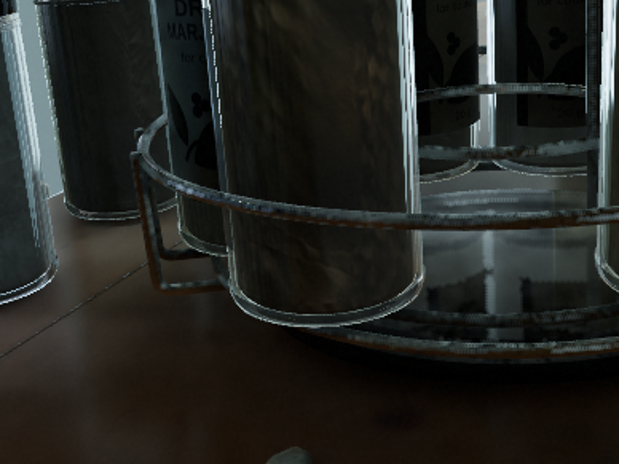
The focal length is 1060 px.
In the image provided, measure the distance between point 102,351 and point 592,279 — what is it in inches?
4.67

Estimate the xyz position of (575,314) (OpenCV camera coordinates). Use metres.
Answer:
(0.055, 0.017, 0.223)

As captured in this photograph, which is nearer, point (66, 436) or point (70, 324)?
point (66, 436)

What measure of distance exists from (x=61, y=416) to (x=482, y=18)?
60.6 cm

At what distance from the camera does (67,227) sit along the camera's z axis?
0.357 m

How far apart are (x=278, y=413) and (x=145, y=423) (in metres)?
0.027

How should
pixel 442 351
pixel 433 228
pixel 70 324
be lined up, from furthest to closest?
pixel 70 324 > pixel 442 351 > pixel 433 228

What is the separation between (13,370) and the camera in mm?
250

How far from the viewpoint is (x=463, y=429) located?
0.208 m

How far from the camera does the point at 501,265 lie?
0.269 m

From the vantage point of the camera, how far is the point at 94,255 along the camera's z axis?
326mm

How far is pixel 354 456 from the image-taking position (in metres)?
0.201

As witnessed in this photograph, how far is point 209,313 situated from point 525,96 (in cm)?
11.0

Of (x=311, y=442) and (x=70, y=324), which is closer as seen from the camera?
(x=311, y=442)

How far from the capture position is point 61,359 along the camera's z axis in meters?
0.254

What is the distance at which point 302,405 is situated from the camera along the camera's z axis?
22.2 cm

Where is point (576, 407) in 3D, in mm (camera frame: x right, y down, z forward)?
(53, 35, 213)
